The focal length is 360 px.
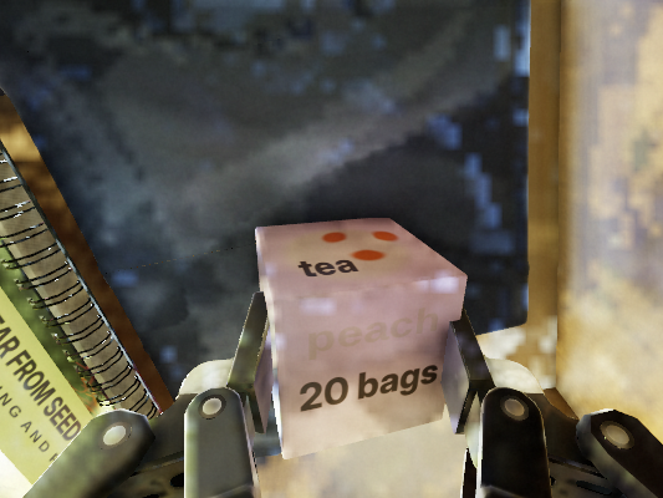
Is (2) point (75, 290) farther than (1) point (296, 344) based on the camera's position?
Yes

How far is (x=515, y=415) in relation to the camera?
0.075 meters

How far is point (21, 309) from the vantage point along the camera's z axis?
145mm

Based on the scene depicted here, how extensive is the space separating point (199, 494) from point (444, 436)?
18.2 cm

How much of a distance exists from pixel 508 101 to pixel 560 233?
8.6cm

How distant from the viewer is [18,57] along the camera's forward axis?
0.409ft

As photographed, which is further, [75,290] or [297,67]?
[75,290]

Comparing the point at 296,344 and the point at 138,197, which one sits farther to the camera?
the point at 138,197

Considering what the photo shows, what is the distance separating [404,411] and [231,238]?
9.2 centimetres

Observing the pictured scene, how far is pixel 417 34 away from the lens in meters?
0.117

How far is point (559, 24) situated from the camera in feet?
0.467

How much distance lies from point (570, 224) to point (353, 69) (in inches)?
4.89

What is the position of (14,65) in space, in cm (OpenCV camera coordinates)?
(-10.8, -6.3, 12.6)

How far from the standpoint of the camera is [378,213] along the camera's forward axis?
143 millimetres

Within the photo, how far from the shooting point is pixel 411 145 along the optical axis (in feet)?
0.433

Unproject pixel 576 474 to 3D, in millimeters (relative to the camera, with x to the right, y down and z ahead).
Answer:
(50, 46, 72)

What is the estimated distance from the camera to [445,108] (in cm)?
12.7
